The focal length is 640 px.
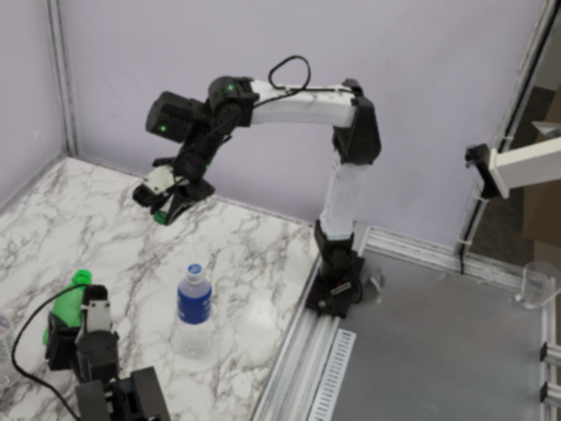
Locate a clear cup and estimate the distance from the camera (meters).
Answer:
(548, 281), 1.434 meters

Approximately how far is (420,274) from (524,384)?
32.3 cm

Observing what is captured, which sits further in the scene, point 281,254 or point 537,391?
point 281,254

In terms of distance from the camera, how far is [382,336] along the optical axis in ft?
4.32

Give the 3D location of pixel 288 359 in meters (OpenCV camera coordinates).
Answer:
(0.016, 0.288, 1.250)

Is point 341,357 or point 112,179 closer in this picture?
point 341,357

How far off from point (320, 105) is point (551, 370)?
2.361 feet

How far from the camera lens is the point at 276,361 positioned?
4.079ft

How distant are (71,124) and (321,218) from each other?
75.5 cm

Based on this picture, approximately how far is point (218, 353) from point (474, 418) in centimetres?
49.2

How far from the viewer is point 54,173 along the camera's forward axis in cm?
160.4

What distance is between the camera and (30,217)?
1.48 meters

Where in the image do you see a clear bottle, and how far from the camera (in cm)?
[192, 316], 114.2 cm

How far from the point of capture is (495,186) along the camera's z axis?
2.212 ft

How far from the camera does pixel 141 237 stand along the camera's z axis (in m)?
1.46

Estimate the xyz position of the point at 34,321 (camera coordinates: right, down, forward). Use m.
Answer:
(-0.478, 0.216, 1.252)

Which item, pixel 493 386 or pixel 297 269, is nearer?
pixel 493 386

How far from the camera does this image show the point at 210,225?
4.967 ft

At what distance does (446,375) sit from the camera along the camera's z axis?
4.126 ft
